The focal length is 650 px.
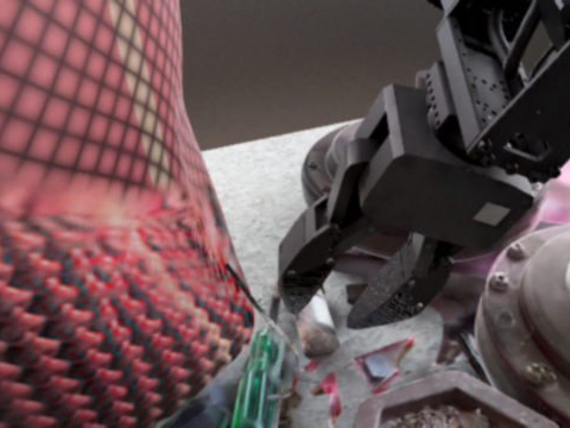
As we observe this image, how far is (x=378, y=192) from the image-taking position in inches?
12.33

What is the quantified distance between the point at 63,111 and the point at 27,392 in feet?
0.307

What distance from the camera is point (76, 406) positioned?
0.784 ft

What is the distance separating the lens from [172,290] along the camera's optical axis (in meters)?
0.262

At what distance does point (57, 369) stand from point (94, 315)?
0.021 m

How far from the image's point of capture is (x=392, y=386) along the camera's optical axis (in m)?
0.418

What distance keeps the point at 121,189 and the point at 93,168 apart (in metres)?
0.020

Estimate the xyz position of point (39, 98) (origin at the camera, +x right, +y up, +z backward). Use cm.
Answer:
(-6.8, 3.2, -18.5)

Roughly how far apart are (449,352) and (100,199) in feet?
0.976

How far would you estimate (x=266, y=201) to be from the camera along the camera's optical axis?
621 mm

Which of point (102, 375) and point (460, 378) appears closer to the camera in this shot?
point (102, 375)

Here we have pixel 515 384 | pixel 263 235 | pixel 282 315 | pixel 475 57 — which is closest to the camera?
pixel 475 57

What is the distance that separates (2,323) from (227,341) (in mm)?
128

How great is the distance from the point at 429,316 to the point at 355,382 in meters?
0.083

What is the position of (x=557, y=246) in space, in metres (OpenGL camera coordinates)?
(0.174, -0.021, -0.411)

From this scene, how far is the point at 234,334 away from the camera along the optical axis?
31.2cm

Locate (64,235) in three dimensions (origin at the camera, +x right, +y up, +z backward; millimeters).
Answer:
(-68, -7, -205)

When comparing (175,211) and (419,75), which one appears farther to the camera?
(419,75)

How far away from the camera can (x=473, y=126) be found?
0.275 meters

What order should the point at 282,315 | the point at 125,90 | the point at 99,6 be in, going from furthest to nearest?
the point at 282,315, the point at 125,90, the point at 99,6

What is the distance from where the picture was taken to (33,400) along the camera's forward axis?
221 millimetres

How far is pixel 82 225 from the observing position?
0.211 metres
